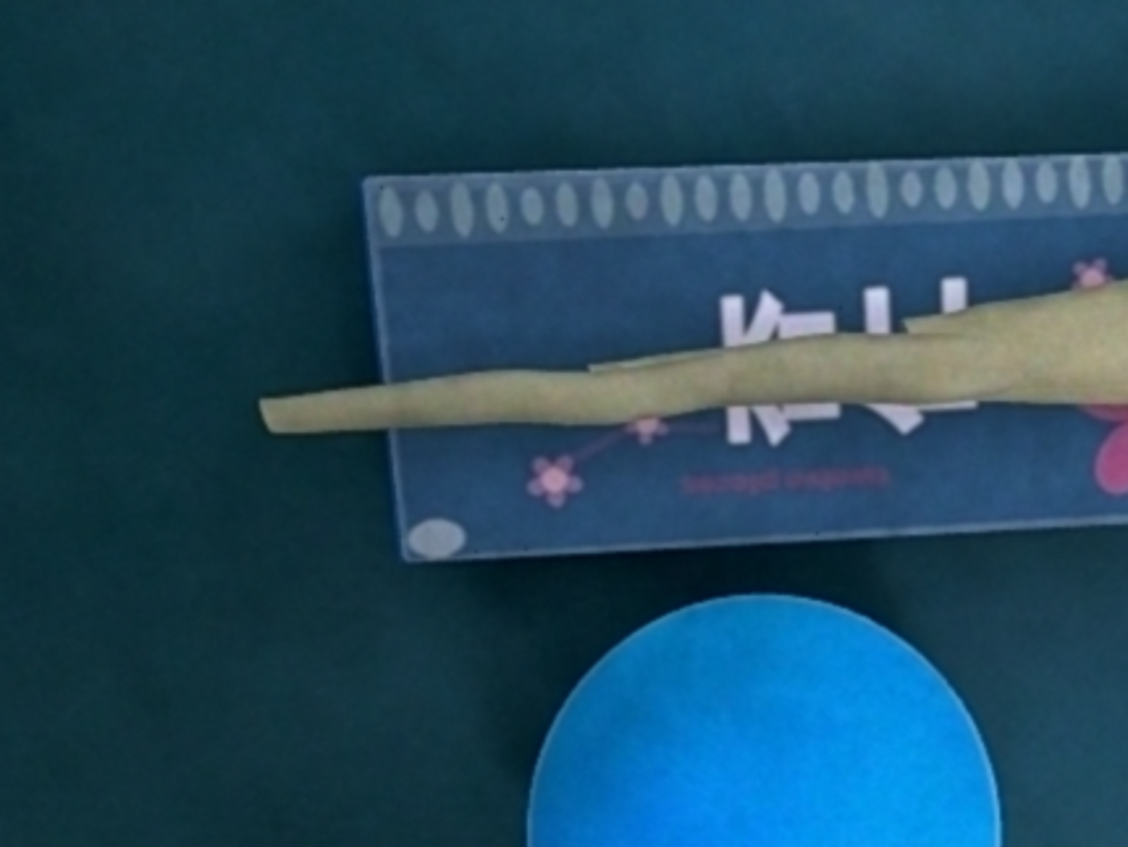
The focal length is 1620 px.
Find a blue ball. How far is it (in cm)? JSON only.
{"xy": [846, 793], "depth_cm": 18.9}
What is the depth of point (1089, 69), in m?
0.230
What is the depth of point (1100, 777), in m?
0.254
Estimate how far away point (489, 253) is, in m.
0.204
